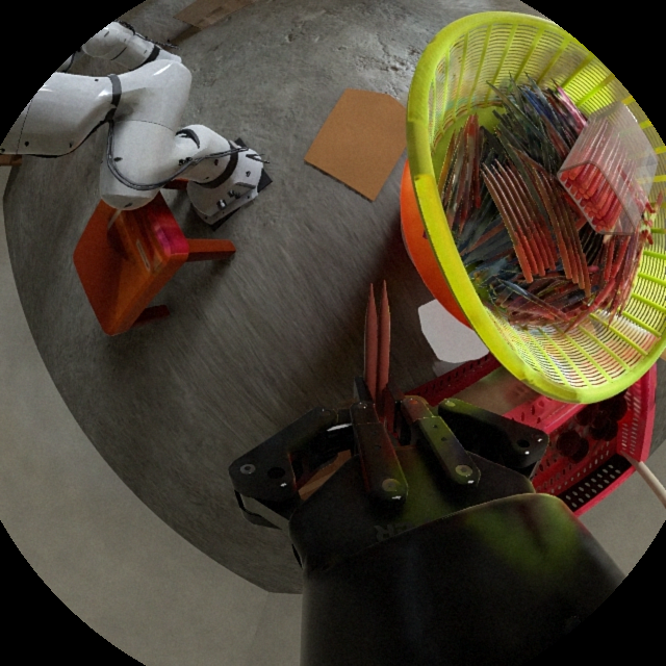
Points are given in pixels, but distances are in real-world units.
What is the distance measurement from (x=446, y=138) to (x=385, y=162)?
0.921ft

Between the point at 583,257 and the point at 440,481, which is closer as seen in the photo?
the point at 440,481

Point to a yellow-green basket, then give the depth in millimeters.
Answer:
(474, 307), 161 millimeters

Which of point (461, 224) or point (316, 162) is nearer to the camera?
point (461, 224)

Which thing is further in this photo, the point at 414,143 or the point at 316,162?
the point at 316,162

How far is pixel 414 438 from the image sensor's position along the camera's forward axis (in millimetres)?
101

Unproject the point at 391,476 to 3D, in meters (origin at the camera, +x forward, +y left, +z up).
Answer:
(0.070, -0.018, -0.043)

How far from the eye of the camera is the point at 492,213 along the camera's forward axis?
24.5 centimetres

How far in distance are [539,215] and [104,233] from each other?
2.534 feet

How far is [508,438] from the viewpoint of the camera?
0.085 m

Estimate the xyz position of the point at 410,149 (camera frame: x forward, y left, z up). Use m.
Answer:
(0.139, -0.051, 0.121)

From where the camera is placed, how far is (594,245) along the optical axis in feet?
0.690

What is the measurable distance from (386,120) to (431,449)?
669 mm

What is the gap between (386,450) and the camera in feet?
0.272

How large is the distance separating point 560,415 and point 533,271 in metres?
0.211

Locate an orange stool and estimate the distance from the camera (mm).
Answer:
[152,238], 386 mm

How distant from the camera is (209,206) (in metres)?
0.527

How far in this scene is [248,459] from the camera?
0.082m

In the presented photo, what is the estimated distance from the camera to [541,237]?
0.736 feet

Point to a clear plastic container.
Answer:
(570, 162)
